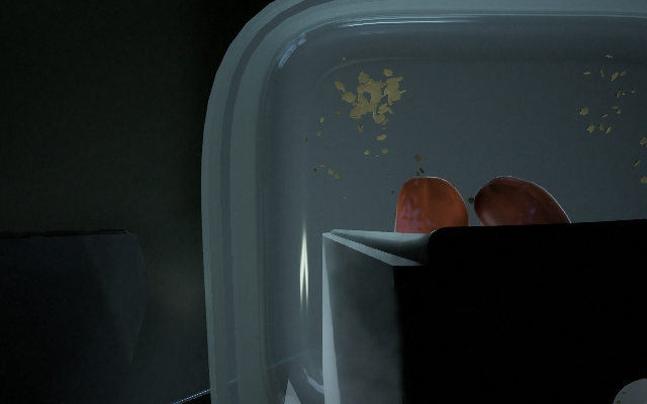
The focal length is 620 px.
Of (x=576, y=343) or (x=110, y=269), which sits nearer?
(x=576, y=343)

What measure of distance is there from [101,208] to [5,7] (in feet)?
0.12

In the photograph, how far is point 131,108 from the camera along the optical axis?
0.358ft

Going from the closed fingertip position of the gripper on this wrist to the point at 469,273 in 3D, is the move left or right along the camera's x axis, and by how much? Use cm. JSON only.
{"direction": "right", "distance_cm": 2.2}

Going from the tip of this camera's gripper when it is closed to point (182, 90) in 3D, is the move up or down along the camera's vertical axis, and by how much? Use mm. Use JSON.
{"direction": "up", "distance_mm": 27}

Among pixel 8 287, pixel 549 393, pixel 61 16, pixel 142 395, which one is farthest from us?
pixel 142 395

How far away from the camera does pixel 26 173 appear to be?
11.3cm

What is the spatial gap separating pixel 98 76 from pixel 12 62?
1.5 cm

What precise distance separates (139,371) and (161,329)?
11mm

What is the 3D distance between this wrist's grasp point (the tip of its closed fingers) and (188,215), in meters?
0.03

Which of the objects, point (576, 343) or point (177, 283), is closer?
point (576, 343)

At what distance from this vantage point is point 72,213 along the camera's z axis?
0.12 metres

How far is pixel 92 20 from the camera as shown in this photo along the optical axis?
0.345ft

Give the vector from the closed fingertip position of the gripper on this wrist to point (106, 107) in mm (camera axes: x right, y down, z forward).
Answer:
(-26, -25, 22)

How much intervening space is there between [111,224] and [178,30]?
3.8 cm

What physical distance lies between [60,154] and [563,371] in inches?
4.27

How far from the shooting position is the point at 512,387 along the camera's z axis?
0.075ft

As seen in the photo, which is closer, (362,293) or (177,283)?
(362,293)

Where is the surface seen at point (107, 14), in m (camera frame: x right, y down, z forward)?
(-0.037, -0.032, 0.105)

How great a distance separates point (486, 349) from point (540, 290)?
0.033 ft

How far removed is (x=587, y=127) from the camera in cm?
10.6

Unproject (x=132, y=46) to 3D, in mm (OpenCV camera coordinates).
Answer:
(-33, -27, 106)

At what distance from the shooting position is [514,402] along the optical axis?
0.075 ft

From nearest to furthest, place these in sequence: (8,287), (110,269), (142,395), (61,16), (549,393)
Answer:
(549,393), (8,287), (110,269), (61,16), (142,395)

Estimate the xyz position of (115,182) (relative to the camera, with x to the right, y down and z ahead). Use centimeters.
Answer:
(-3.8, -0.4, 11.3)

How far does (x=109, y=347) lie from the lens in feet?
0.24

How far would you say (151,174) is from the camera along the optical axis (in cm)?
11.2
